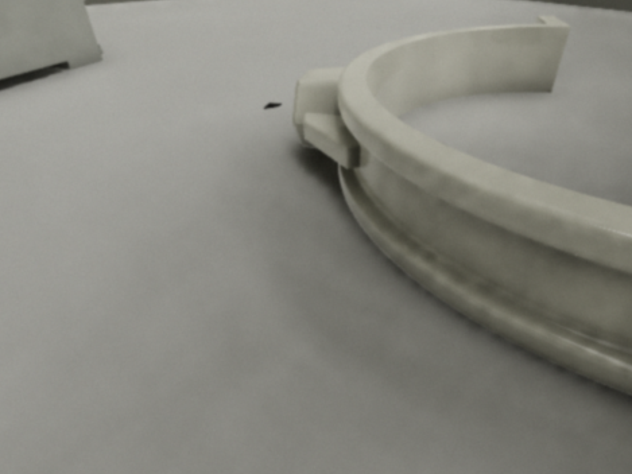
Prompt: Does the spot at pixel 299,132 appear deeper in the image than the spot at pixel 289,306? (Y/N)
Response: Y

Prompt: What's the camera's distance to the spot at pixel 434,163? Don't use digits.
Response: five centimetres

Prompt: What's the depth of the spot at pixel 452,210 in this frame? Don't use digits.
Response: five centimetres

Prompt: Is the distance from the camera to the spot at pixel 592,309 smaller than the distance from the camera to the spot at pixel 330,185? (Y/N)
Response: Y

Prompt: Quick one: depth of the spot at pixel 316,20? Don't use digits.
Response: twenty-five centimetres

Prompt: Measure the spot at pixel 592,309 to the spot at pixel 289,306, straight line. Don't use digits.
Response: four centimetres

